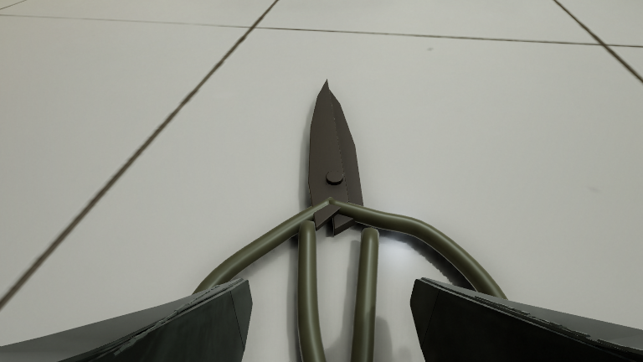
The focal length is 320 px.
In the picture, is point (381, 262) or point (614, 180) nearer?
point (381, 262)

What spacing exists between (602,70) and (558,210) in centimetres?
16.3

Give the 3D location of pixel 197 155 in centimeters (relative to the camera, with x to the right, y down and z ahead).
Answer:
(-6.7, -1.4, 17.4)

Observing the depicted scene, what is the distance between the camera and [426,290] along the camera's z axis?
8.5cm

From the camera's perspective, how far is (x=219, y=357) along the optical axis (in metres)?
0.069

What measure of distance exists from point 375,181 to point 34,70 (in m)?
0.280

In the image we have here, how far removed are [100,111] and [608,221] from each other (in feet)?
0.919

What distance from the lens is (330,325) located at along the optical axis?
10.8 cm

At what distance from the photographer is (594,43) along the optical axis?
0.878 ft

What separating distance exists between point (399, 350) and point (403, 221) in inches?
1.83

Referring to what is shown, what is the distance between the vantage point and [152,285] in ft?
0.394

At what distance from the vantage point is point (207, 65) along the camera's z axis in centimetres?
25.1

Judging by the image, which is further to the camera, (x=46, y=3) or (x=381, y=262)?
(x=46, y=3)

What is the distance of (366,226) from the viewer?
137 mm

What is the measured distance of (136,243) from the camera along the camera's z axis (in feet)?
0.438

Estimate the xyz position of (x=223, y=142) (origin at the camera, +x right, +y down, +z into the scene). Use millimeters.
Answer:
(-55, -21, 181)

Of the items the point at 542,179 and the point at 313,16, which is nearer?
the point at 542,179
